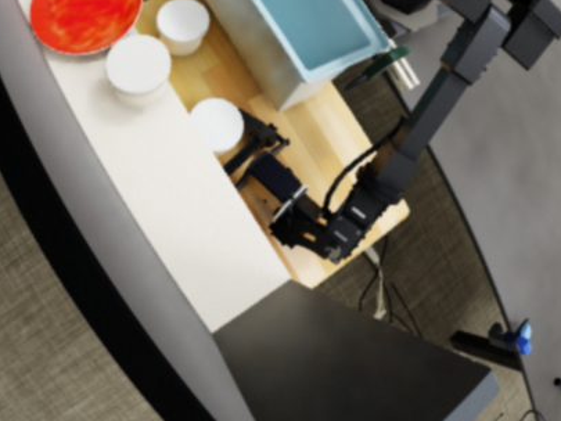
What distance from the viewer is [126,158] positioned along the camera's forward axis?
0.26 meters

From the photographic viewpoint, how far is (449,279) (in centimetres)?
138.2

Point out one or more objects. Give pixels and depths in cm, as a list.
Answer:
- red plate (99, 15): 25.4 cm
- light blue bin (259, 4): 30.1 cm

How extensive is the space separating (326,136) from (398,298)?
1.01 meters

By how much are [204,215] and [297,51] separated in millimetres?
259

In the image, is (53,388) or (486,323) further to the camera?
(486,323)

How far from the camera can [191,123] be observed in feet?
0.90

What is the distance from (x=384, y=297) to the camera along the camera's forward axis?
128.9 cm

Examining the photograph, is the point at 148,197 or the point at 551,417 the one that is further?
the point at 551,417

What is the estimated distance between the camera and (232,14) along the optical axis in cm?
37.2

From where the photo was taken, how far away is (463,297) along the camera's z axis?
4.597 feet

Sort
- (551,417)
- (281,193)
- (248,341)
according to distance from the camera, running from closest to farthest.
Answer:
(248,341) → (281,193) → (551,417)

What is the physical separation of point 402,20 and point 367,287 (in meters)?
0.95

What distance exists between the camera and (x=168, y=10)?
0.36 metres

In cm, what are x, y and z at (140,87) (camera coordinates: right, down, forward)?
(-9.0, -8.0, 22.8)

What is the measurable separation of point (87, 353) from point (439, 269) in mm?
1266

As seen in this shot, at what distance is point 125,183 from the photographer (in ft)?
0.84

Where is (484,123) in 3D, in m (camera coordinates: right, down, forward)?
(0.356, -0.152, 0.592)
